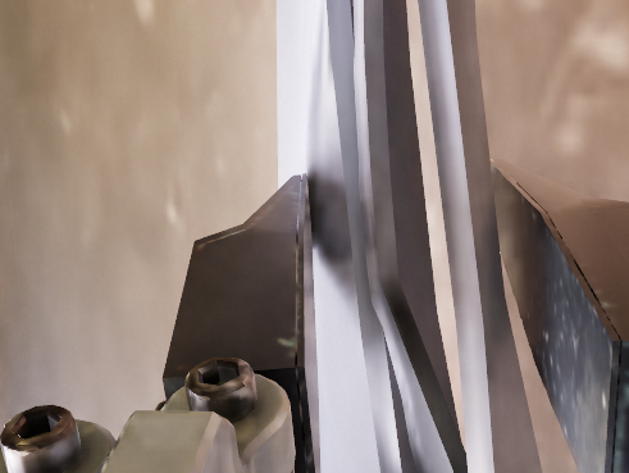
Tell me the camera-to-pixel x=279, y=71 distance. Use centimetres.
~15.5 cm
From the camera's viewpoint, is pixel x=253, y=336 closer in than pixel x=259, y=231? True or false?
true
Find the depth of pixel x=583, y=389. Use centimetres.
~8.8 cm
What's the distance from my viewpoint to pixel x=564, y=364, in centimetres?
~9.5 cm
